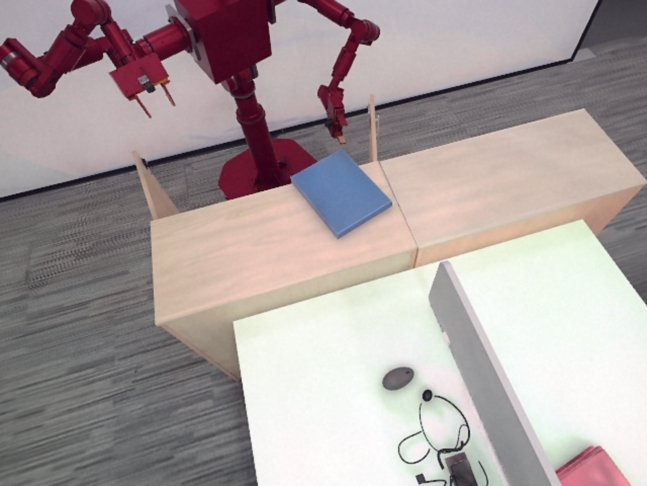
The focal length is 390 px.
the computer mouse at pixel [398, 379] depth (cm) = 123
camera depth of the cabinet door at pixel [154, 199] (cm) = 162
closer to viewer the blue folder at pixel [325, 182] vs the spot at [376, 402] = spot at [376, 402]
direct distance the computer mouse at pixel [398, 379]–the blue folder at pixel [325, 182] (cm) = 73
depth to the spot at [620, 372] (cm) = 120
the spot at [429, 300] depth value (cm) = 136
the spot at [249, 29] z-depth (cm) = 156
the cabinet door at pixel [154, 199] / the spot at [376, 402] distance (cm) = 115
